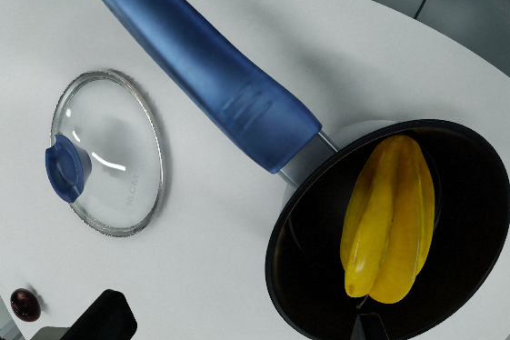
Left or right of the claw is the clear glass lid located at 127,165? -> left
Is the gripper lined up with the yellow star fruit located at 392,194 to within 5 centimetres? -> no
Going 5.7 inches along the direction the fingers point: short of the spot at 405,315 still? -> no
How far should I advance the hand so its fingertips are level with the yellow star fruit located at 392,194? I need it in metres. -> 0.083 metres
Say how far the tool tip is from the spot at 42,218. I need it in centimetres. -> 37.5 centimetres
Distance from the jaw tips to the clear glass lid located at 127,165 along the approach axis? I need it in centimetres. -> 11.1 centimetres
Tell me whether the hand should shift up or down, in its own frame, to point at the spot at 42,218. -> down
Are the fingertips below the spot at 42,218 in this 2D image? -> yes
